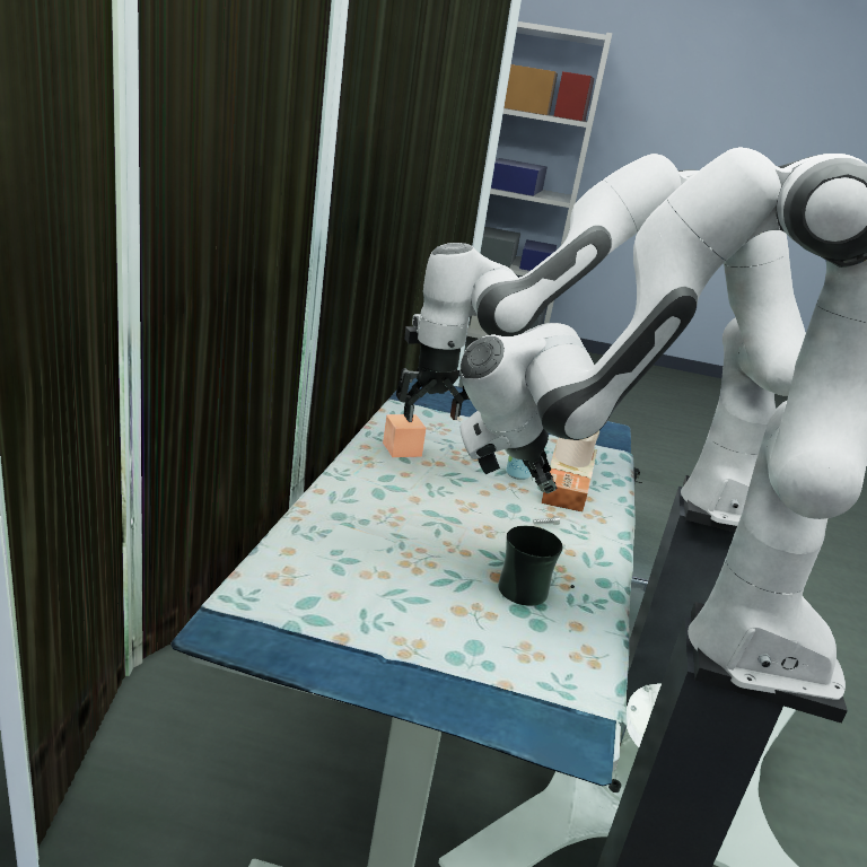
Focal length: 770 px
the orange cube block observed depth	1.6 metres
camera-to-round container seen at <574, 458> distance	1.6 metres
